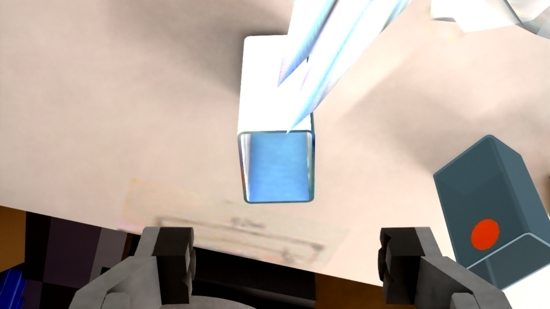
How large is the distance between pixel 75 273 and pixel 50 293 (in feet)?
0.44

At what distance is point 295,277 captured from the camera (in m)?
0.44

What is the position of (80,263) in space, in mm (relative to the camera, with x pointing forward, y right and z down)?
(1502, -502, 281)

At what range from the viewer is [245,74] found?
249mm

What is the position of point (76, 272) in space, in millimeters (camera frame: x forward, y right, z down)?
(1530, -521, 310)

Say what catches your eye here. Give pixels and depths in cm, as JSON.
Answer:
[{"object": "blue-grey case", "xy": [498, 186], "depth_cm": 28.9}]

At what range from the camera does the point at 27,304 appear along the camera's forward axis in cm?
163.9

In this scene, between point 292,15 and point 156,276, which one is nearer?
point 292,15

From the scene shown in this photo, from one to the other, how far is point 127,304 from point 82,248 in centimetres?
140.2

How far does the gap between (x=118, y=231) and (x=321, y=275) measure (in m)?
0.78

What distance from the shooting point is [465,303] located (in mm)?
144

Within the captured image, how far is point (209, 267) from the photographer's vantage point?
1.375 ft

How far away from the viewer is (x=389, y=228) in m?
0.18

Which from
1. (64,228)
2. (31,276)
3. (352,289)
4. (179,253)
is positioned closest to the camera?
(179,253)

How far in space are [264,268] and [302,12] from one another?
1.081 feet

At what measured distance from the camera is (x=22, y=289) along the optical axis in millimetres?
1520

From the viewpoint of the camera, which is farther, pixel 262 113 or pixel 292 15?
pixel 262 113

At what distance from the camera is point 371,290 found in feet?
2.36
